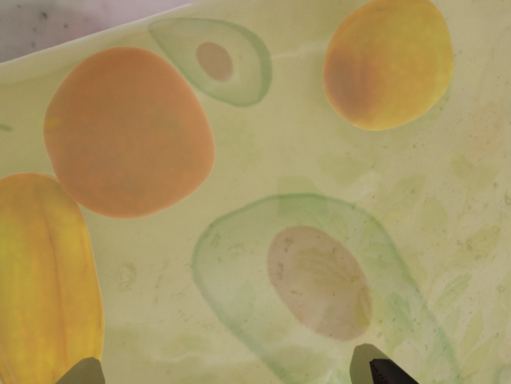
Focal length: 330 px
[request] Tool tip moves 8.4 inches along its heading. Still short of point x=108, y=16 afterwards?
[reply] No
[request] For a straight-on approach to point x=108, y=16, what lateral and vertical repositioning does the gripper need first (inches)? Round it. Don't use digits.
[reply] Left by two inches, up by four inches
